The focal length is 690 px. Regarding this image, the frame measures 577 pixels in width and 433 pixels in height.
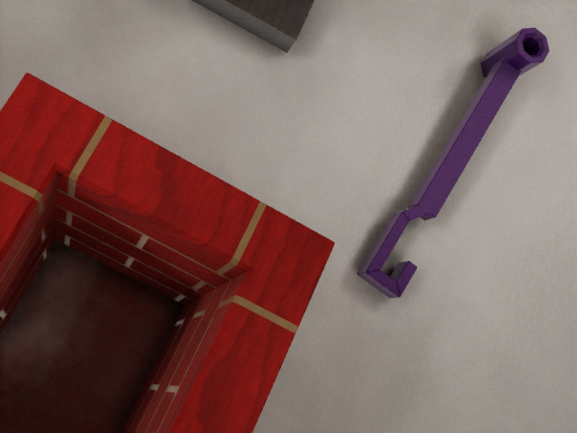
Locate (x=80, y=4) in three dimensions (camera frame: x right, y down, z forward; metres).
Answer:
(-0.067, -0.068, 0.221)

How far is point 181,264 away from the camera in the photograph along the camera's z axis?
16.2cm

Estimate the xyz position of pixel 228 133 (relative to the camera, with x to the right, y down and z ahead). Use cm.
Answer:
(-2.0, -2.8, 22.8)

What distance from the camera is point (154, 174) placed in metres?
0.139

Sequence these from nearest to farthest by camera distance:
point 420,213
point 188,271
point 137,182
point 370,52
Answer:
1. point 137,182
2. point 188,271
3. point 420,213
4. point 370,52

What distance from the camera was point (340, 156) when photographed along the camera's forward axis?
239mm

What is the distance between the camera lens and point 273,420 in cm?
21.2

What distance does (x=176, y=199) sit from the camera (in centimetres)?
13.9

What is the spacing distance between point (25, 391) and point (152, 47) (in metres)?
0.114

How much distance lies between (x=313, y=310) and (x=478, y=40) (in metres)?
0.129

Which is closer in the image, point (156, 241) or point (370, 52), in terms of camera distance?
point (156, 241)

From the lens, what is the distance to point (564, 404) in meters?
0.246

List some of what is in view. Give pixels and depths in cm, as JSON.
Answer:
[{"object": "purple hooked bar", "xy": [431, 194], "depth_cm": 23.4}]

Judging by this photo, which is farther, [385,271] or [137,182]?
[385,271]

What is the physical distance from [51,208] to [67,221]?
0.017 m

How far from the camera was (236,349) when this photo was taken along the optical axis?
13.7cm

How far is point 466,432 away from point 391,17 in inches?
5.98

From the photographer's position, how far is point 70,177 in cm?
13.5
